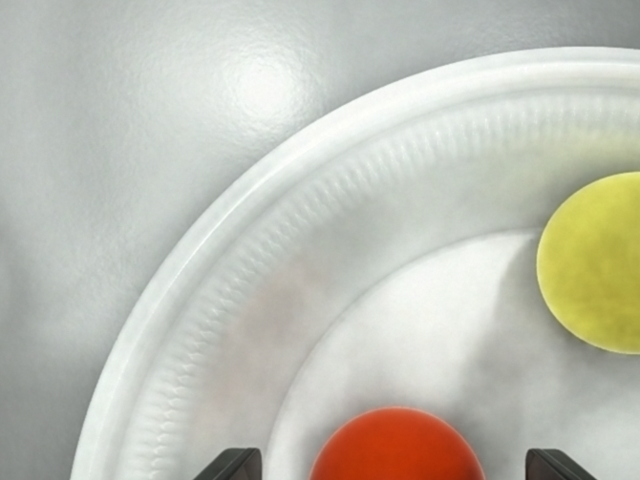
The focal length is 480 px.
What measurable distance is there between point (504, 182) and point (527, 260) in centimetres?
2.3

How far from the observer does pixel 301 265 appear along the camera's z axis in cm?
11.5

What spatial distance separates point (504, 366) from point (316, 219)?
0.204 ft

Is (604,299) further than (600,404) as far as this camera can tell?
No

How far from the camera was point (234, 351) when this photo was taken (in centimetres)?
11.5

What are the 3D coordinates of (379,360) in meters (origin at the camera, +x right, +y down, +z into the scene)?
(0.016, 0.032, 0.124)

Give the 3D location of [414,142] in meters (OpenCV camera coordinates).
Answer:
(0.021, -0.022, 0.108)

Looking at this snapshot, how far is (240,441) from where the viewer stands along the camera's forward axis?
120mm

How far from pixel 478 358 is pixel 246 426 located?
6.2cm

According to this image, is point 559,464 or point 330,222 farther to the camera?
point 330,222

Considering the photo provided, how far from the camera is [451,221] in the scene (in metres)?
0.121

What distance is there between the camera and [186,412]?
0.111 meters

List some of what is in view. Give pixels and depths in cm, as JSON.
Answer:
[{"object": "yellow ball", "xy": [639, 251], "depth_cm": 8.2}]

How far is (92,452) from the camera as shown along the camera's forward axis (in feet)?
0.346

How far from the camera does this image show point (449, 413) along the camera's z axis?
120 millimetres

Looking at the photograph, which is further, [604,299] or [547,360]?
[547,360]

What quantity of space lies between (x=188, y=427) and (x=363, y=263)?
0.056 metres

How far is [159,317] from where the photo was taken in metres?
0.108
